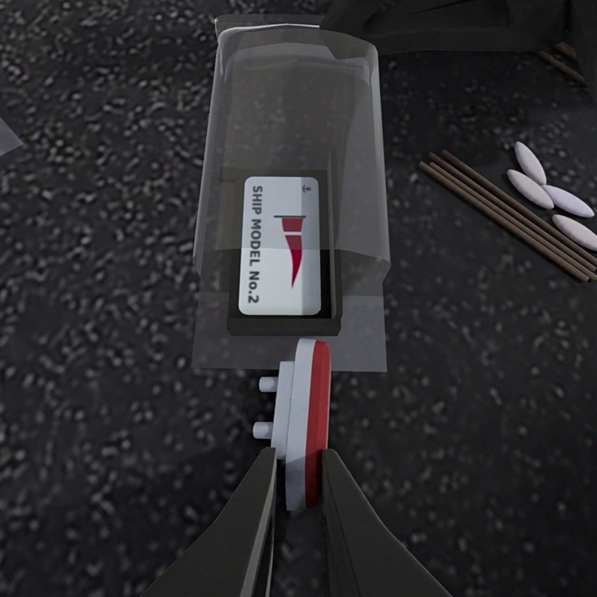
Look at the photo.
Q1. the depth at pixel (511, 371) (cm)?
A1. roughly 12.7 cm

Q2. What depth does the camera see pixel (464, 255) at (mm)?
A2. roughly 140 mm

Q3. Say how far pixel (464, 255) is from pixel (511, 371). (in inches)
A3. roughly 1.7 in

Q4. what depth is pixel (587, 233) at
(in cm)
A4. roughly 13.9 cm

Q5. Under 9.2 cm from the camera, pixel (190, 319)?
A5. no

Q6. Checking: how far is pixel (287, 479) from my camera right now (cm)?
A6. roughly 9.9 cm

